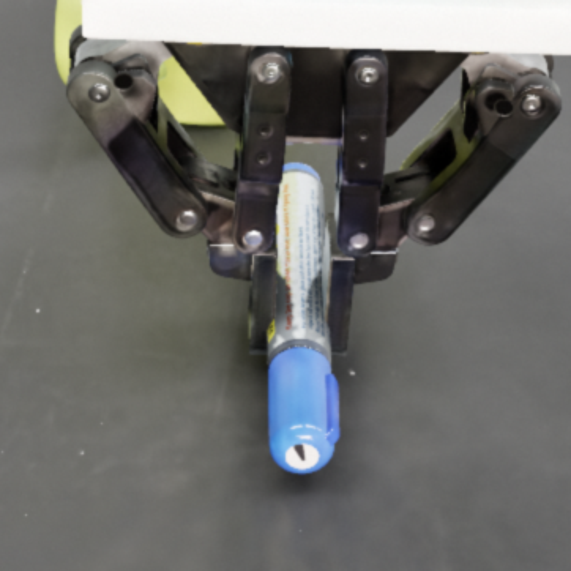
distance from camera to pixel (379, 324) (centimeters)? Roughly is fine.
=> 73
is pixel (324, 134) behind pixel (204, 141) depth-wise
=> no
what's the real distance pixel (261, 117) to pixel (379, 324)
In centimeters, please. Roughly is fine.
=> 10
